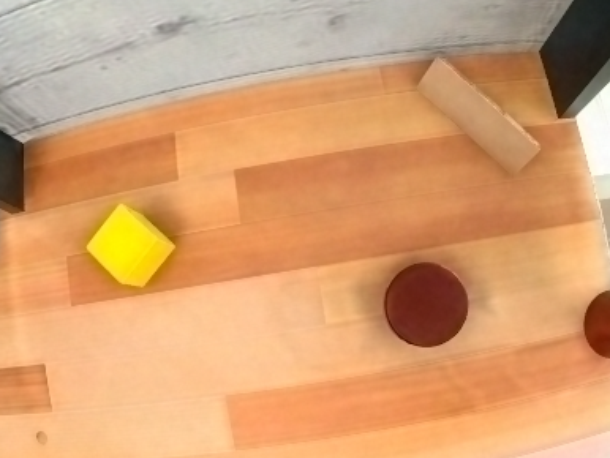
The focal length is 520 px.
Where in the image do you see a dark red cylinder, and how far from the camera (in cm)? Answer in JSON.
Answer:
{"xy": [424, 299], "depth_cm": 24.4}

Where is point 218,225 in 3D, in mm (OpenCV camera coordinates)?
(-46, -2, 277)

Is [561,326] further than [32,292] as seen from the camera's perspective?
No

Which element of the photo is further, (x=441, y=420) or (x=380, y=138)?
(x=380, y=138)

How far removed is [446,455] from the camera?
0.807ft

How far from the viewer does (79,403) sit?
0.874ft

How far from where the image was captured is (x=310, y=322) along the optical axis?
264 millimetres

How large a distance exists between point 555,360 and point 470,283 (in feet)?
0.213

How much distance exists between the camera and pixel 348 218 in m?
0.272

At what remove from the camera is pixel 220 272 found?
0.894 feet

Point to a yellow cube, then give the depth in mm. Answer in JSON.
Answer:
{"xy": [127, 253], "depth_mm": 248}

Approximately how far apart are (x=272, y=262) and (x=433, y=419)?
0.387ft

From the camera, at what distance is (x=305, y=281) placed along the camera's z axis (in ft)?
0.879

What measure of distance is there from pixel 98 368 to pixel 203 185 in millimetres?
119

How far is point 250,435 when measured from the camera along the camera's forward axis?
25.6 cm

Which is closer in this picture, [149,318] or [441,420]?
[441,420]

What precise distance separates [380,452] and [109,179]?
8.41 inches

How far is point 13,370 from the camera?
27.3 cm

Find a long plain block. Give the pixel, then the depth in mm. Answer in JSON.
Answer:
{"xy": [479, 111], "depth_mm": 260}

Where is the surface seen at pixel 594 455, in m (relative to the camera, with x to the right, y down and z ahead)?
(0.160, 0.126, 0.237)
